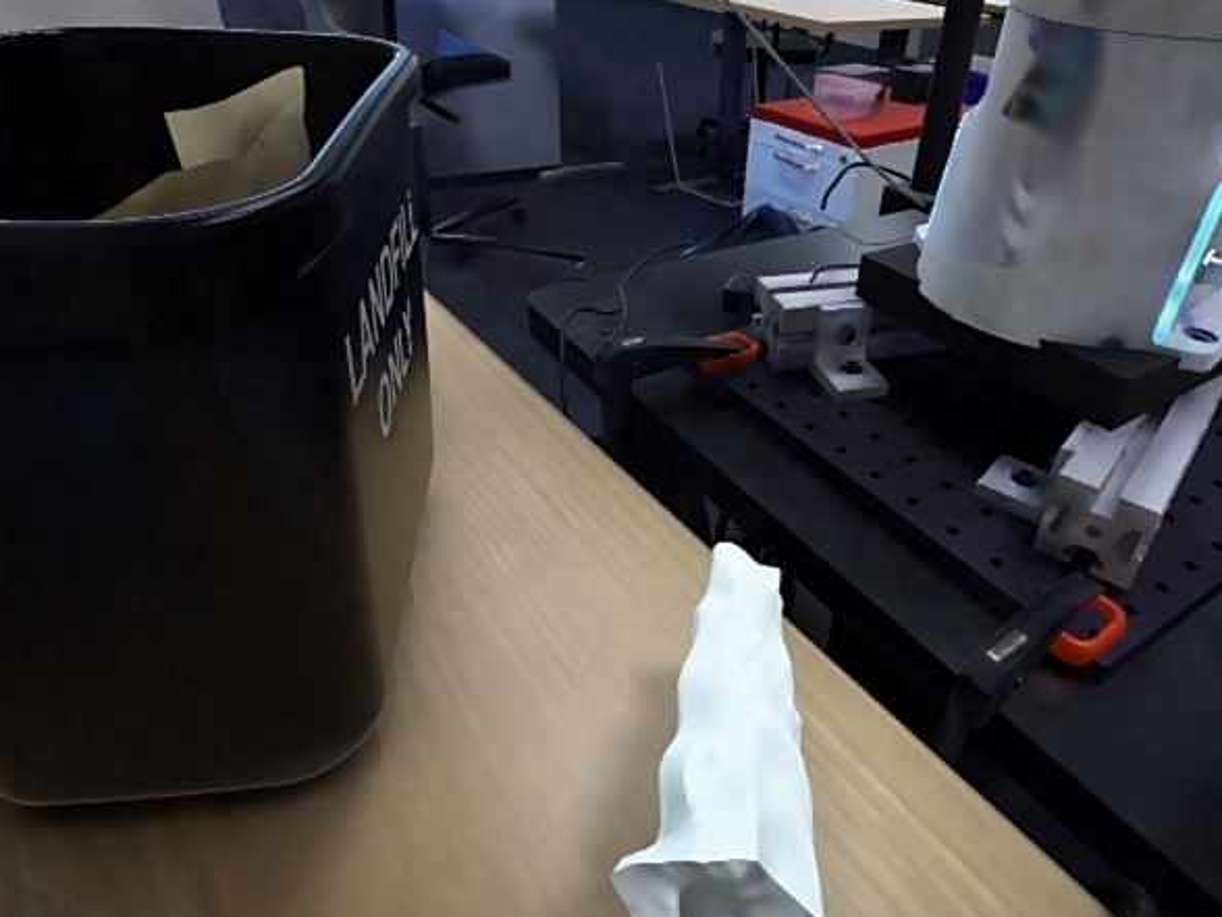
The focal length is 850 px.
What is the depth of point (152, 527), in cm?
17.1
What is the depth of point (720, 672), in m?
0.200
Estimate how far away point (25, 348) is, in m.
0.145
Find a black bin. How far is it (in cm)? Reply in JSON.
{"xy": [63, 574], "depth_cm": 17.5}
